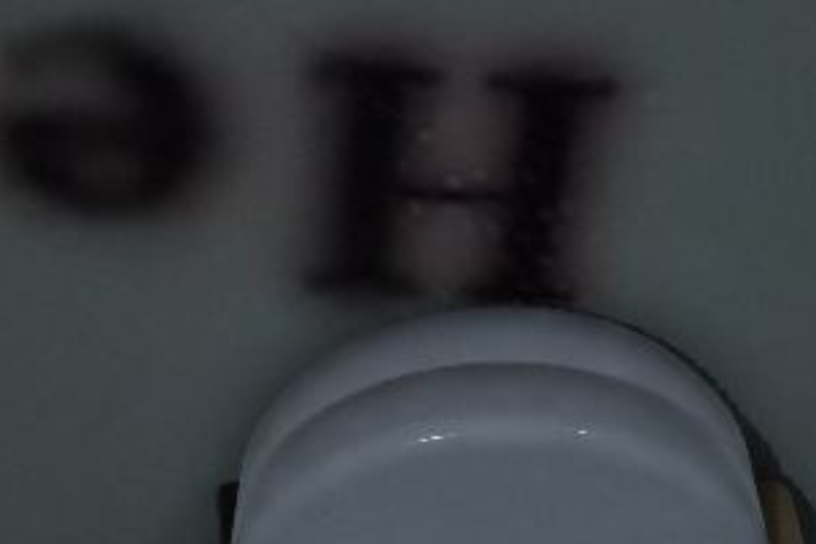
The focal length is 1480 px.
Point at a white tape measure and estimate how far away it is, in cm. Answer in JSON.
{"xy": [593, 486], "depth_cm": 12.4}
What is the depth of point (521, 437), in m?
0.121
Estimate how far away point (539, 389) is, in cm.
12.4
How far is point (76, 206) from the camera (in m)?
0.127
